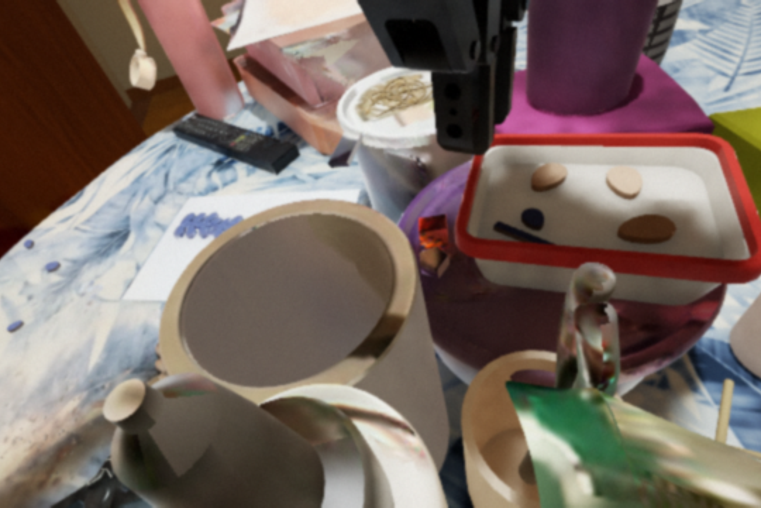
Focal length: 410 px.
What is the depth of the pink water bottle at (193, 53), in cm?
54.4
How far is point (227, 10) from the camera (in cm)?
53.9
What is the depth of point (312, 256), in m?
0.205
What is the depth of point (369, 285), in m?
0.212
